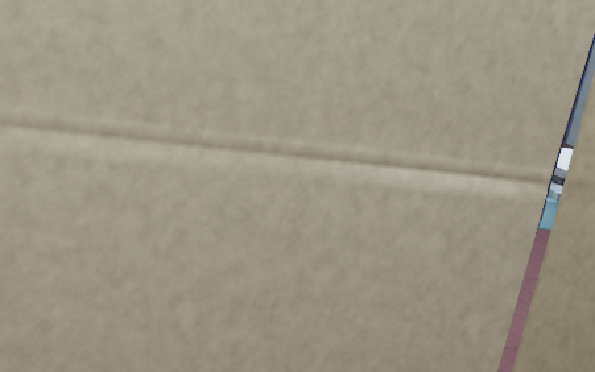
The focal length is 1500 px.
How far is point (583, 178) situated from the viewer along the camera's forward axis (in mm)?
2465

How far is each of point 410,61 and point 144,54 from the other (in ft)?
1.421

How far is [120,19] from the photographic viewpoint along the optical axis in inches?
77.94

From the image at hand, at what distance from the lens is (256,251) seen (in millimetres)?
2205

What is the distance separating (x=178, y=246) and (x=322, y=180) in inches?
9.52

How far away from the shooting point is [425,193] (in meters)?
2.326

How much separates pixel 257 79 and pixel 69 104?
0.278m

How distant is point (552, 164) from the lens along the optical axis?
8.003ft

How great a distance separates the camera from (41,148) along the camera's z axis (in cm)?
198.5

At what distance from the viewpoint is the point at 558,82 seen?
2387 mm

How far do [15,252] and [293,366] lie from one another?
0.507 metres

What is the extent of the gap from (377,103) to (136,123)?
1.271ft

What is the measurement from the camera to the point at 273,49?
82.99 inches

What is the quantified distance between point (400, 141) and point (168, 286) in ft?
1.377

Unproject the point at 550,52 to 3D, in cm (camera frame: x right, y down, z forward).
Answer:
(40.2, -21.3, 235.9)

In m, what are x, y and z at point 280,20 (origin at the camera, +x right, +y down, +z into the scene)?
(-0.024, -0.232, 2.097)

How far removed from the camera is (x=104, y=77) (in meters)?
1.998

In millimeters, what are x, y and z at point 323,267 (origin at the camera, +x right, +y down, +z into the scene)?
(40, 123, 2275)
